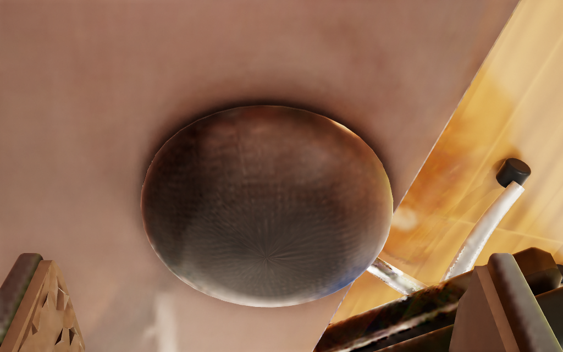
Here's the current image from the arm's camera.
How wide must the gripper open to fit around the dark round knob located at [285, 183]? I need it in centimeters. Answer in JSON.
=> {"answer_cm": 5.2}
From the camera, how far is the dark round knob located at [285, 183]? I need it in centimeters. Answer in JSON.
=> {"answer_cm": 10.5}
